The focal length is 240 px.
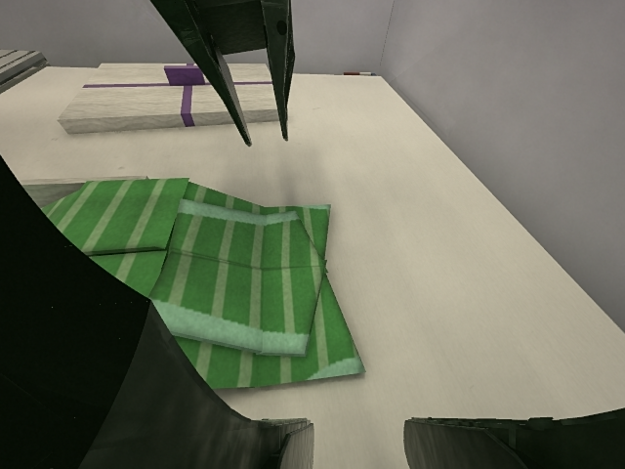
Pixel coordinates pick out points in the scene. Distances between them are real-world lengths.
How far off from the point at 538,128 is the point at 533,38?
0.338ft

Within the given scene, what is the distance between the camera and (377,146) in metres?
0.370

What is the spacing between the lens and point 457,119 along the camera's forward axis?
381 mm

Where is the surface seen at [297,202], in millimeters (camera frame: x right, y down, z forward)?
(-15, -37, 279)

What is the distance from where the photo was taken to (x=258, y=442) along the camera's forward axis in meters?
0.033

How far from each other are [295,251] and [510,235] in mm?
247

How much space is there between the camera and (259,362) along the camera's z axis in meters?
0.163

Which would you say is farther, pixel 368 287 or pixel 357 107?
pixel 357 107

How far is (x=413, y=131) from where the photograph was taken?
0.408 meters

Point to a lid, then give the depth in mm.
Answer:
(183, 95), 406 mm

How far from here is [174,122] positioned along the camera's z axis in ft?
1.217

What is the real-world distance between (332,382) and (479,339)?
12.5 centimetres

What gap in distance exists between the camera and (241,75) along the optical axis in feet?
1.575

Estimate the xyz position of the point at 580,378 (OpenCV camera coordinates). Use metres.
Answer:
(0.205, 0.109, 0.163)

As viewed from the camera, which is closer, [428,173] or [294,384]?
[294,384]

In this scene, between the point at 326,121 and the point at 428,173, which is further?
the point at 326,121

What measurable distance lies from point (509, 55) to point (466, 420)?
0.424 m

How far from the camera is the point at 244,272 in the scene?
0.636ft
